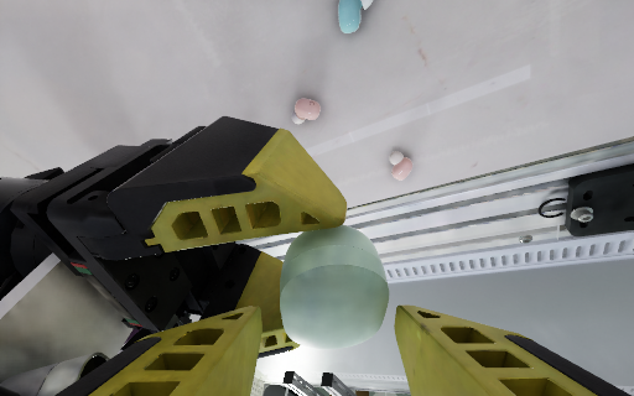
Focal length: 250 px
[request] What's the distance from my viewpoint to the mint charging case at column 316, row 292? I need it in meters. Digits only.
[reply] 0.08
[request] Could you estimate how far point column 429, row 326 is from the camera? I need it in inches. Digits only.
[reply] 3
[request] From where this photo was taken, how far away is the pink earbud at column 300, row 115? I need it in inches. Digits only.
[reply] 8
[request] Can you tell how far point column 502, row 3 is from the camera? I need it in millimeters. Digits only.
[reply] 154
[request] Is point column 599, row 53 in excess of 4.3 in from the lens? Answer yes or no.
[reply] yes
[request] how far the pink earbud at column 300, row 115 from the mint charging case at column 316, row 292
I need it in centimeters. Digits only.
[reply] 16
